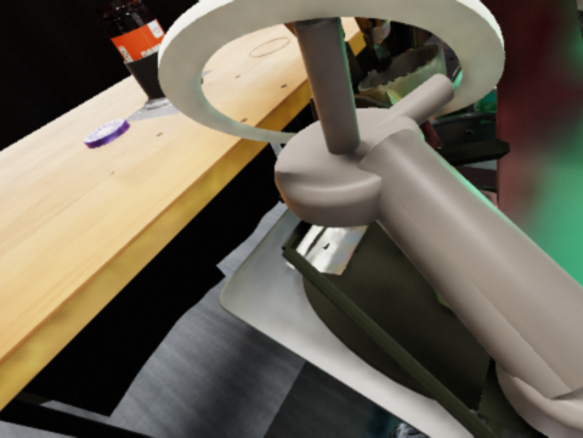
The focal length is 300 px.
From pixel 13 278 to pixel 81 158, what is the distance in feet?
0.728

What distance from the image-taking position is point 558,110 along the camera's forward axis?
8.7cm

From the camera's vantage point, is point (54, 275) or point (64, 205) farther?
point (64, 205)

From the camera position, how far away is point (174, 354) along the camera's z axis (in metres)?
1.241

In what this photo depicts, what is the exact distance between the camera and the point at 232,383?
1.064m

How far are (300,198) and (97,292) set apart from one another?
23.9cm

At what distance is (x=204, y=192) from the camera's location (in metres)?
0.308

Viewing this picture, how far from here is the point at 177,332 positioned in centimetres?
131.0

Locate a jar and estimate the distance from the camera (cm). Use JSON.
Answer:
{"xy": [123, 28], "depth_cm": 45.0}

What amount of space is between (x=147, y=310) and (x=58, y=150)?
0.866 m

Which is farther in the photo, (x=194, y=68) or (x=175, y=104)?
(x=175, y=104)

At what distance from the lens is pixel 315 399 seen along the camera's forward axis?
3.029 ft

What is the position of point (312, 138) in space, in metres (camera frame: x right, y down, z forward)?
(0.007, -0.026, 0.096)

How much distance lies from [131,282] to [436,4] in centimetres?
129.3

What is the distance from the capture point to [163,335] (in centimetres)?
130.6

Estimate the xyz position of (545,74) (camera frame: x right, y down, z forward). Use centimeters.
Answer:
(8.0, -4.5, 8.6)

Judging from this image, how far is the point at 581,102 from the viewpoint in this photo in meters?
0.083
